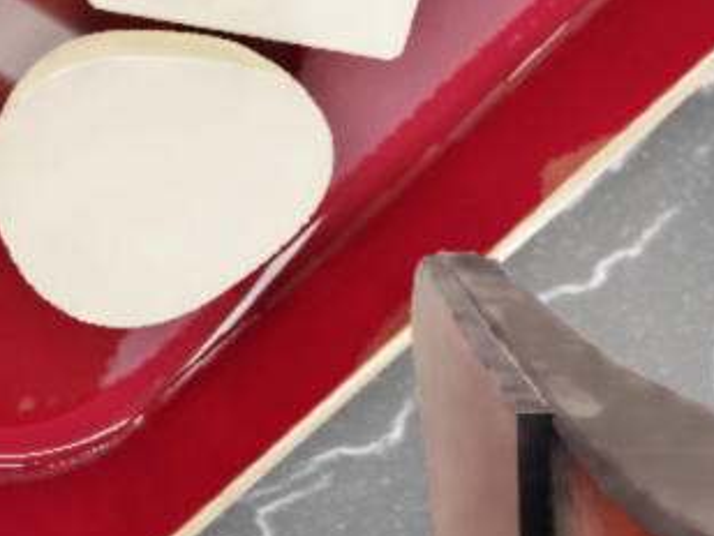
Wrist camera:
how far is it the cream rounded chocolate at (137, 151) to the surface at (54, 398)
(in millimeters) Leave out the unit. 46
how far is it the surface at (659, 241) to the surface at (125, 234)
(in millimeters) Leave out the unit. 73
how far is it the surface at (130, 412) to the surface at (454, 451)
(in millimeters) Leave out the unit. 80
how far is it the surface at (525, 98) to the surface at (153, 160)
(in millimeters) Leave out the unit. 45
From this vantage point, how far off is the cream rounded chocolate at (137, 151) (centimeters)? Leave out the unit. 16.5
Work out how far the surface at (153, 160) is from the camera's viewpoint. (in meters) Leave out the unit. 0.166
